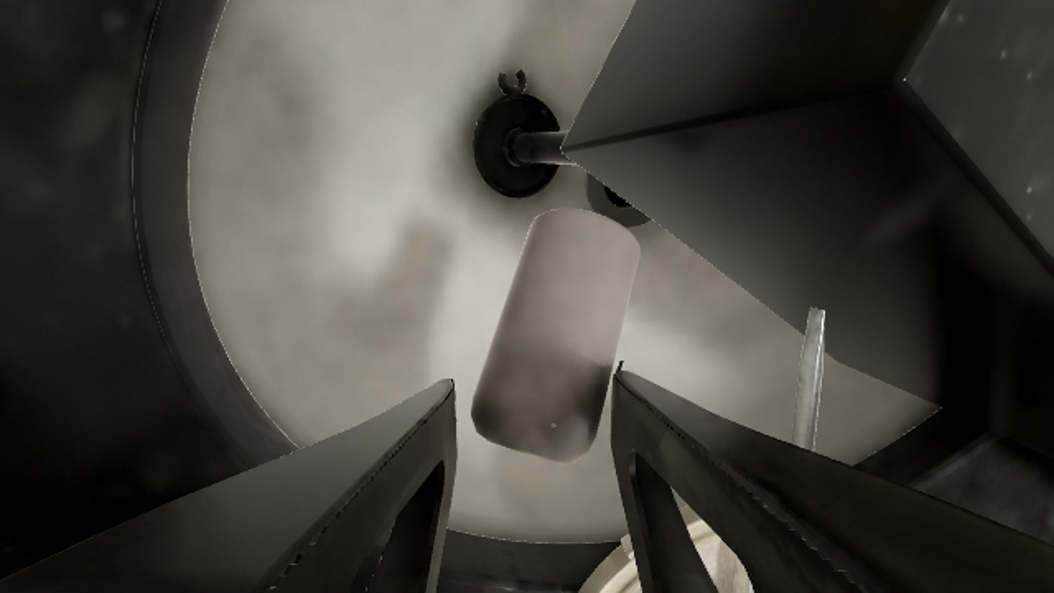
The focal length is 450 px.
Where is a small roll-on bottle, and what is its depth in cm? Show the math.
Pixel: (560, 300)
Edge pixels: (522, 452), (601, 215)
Apparent size = √((601 − 522)² + (452 − 215)²) = 250 px
True size ≈ 5.3 cm
Distance = focal length × true size / apparent size = 450 × 5.3 / 250 = 9.5 cm
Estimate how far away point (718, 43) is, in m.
0.083
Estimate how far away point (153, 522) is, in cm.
3.6
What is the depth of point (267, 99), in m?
0.150
